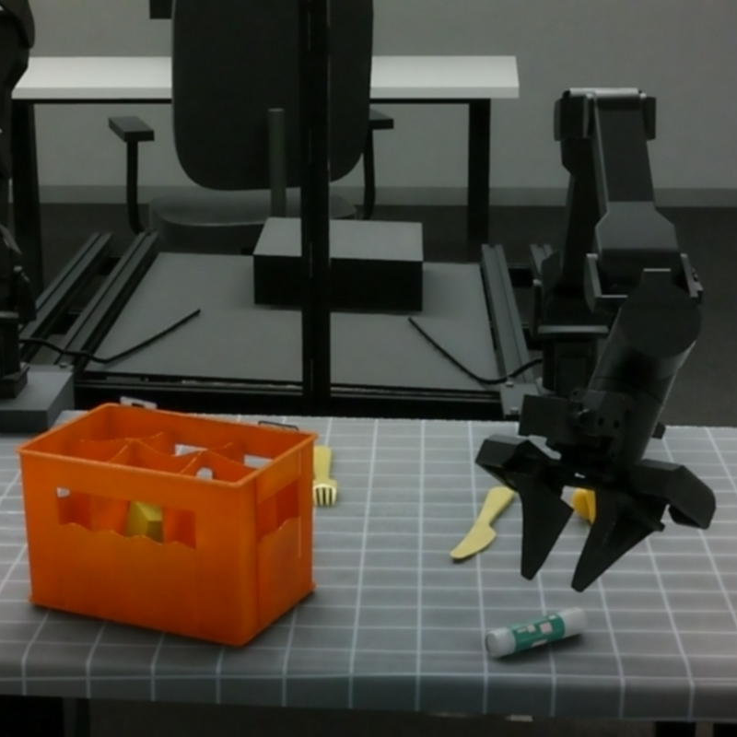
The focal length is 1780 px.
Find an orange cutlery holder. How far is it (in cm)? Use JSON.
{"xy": [219, 540], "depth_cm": 129.1}
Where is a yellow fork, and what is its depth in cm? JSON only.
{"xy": [323, 462], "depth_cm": 169.5}
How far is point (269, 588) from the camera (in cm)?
133.8
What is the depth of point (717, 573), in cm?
143.5
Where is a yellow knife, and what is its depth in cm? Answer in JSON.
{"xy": [476, 535], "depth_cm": 151.4}
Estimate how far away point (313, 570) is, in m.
1.454
